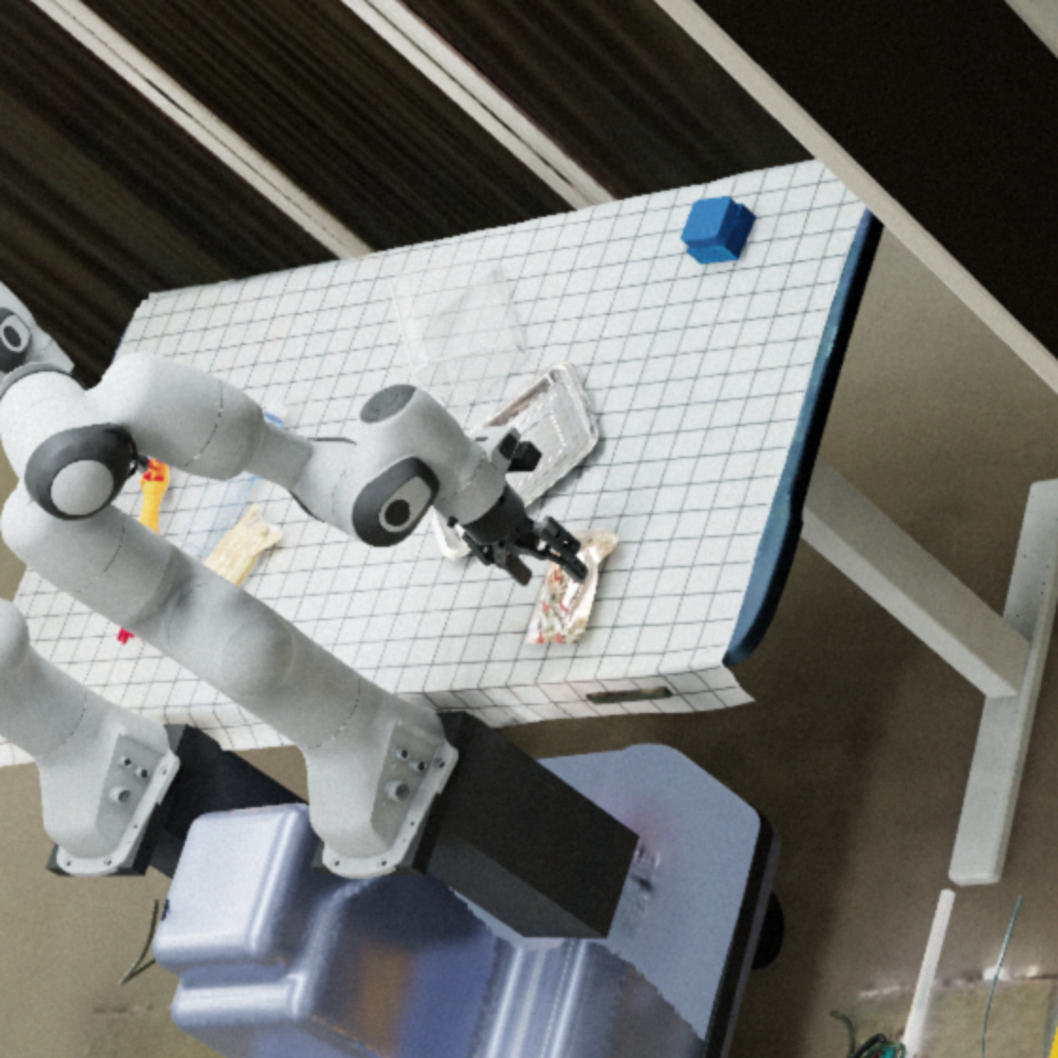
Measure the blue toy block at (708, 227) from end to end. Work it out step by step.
True size ≈ 7.8 cm
Edges: (687, 218), (744, 243)
Size in pixels = sqrt((744 - 687)^2 + (243 - 218)^2) = 62 px
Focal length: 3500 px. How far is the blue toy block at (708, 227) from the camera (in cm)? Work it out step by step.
Depth = focal length * true size / size in pixels = 3500 * 7.8 / 62 = 440.3 cm
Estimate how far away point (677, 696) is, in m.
4.031
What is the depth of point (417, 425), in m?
3.931
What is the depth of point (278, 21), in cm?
503.0
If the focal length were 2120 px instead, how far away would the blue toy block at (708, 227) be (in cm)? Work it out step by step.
Depth = focal length * true size / size in pixels = 2120 * 7.8 / 62 = 266.7 cm
